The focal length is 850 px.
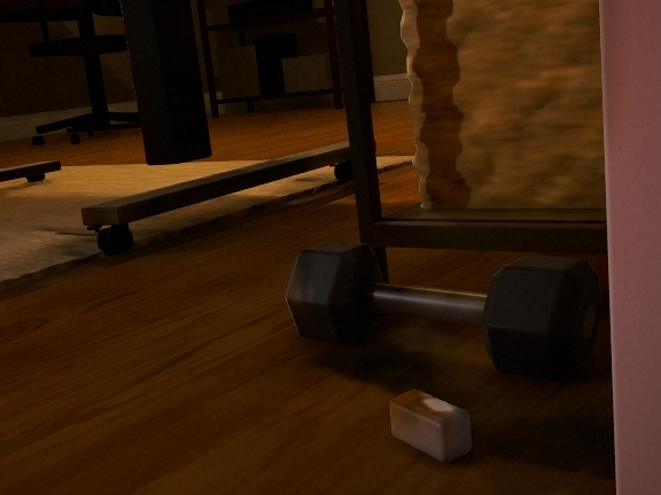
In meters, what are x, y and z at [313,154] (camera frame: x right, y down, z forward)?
(-0.029, -0.165, 1.496)

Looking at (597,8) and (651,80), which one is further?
(597,8)

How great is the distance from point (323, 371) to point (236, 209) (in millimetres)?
796

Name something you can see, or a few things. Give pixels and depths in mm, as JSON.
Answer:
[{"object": "dumbbell", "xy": [555, 335], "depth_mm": 555}, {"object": "small rounded block", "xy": [420, 410], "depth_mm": 494}]

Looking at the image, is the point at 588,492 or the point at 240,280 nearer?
the point at 588,492

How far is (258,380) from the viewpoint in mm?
644

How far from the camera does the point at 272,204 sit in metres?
1.477

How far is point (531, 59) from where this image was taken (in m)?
0.680

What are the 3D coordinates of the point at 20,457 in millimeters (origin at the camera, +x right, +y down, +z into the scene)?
(-202, 137, 552)

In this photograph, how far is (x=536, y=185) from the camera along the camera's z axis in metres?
0.706

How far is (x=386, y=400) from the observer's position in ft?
1.909

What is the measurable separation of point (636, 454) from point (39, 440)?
18.43 inches

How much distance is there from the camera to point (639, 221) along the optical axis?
0.626 ft

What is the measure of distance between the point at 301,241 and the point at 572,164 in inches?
20.65

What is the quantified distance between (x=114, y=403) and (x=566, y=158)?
1.319 feet

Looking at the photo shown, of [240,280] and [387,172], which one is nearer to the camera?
[240,280]

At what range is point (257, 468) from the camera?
19.77 inches

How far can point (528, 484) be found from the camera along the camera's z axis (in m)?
0.451
